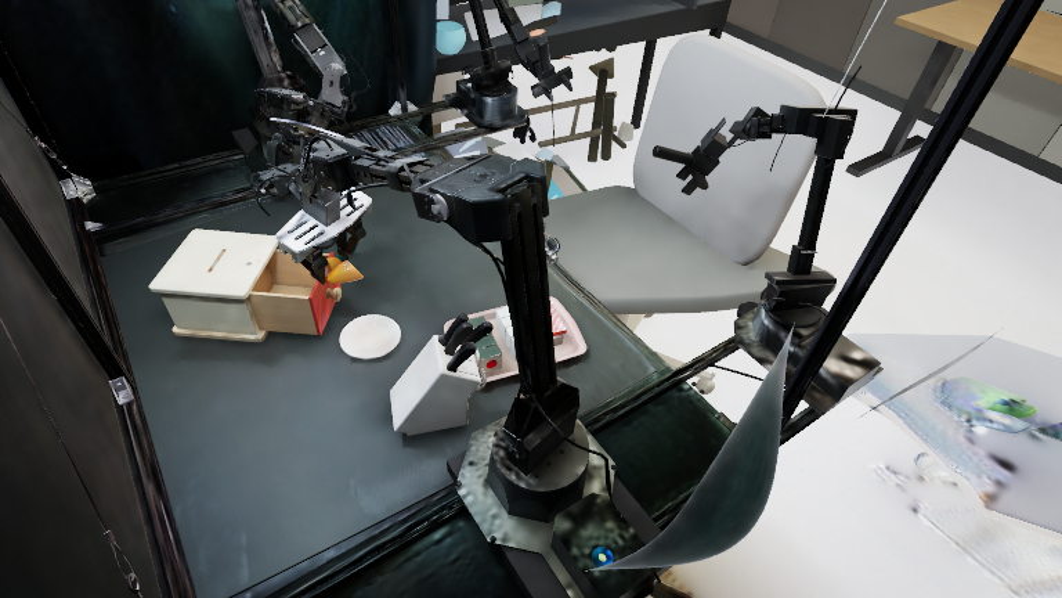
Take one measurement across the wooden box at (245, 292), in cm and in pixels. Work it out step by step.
Real size ~ 18.4 cm
Edge pixels: (241, 341), (250, 234)
Size in pixels = sqrt((250 - 241)**2 + (341 - 234)**2) = 107 px
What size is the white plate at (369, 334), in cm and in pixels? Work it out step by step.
Real size ~ 10.0 cm
Edge pixels: (340, 337), (400, 337)
Size in pixels = 400 - 340 = 60 px
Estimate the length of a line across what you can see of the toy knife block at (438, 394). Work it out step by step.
Real size ~ 11.1 cm
Edge pixels: (402, 375), (467, 410)
Size in pixels = sqrt((467 - 402)**2 + (410 - 375)**2) = 74 px
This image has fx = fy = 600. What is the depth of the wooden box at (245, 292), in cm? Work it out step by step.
Depth = focal length * real size / size in pixels = 600 * 18.4 / 107 = 103.2 cm
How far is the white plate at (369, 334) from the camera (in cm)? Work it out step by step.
Depth = focal length * real size / size in pixels = 600 * 10.0 / 60 = 100.0 cm
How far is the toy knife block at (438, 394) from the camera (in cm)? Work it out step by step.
Depth = focal length * real size / size in pixels = 600 * 11.1 / 74 = 90.0 cm
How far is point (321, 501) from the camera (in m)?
0.807
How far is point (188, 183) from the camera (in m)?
1.320
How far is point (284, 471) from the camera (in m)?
0.836
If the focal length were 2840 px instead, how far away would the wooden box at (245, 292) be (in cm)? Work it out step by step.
Depth = focal length * real size / size in pixels = 2840 * 18.4 / 107 = 488.4 cm
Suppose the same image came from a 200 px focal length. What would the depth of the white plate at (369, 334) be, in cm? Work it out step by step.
Depth = focal length * real size / size in pixels = 200 * 10.0 / 60 = 33.3 cm
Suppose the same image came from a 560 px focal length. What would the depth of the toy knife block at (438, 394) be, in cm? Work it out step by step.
Depth = focal length * real size / size in pixels = 560 * 11.1 / 74 = 84.0 cm
